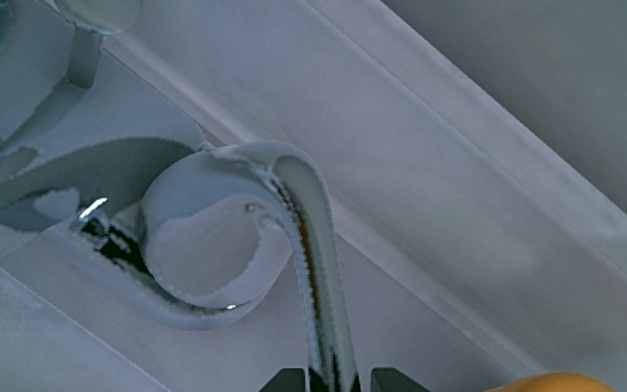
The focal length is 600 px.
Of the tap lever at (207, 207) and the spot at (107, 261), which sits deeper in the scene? the spot at (107, 261)
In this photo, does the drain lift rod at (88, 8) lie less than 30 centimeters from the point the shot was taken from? yes
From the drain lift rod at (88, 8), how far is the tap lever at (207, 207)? 4.7 centimeters
